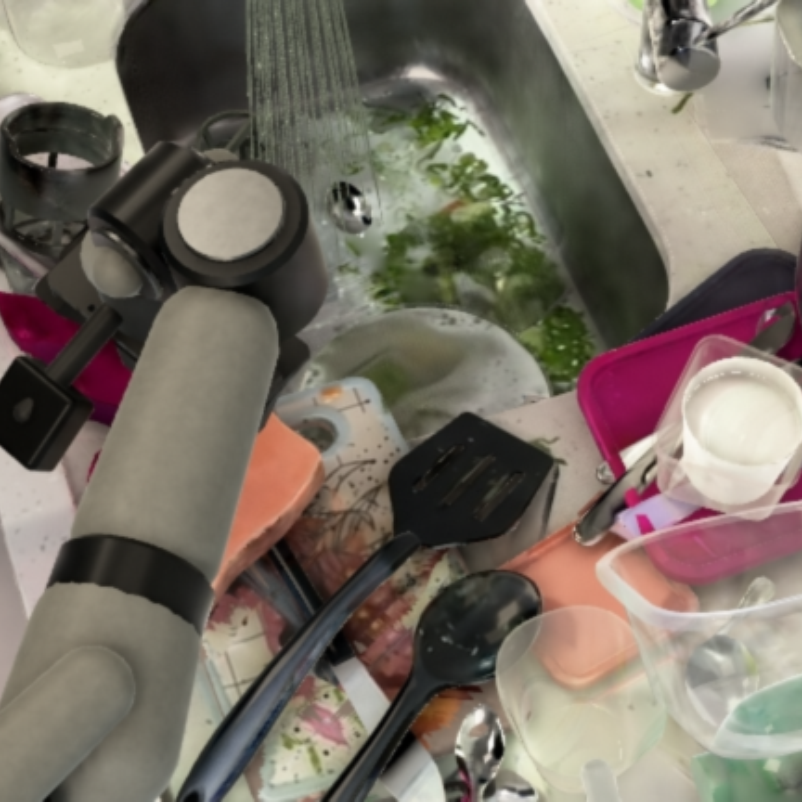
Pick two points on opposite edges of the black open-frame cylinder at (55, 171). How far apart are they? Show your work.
True span ≈ 9.9 cm
Edge pixels: (45, 256), (65, 102)
Span in the image = sqrt((65 - 45)^2 + (256 - 102)^2) = 155 px
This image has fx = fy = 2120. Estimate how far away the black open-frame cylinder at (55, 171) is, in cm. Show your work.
Distance from the camera = focal length * true span / span in the image = 2120 * 9.9 / 155 = 135.4 cm
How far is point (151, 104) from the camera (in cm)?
161.3
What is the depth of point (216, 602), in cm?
120.2
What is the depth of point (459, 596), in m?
1.19
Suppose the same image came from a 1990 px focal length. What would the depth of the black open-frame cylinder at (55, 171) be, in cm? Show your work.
Distance from the camera = focal length * true span / span in the image = 1990 * 9.9 / 155 = 127.1 cm
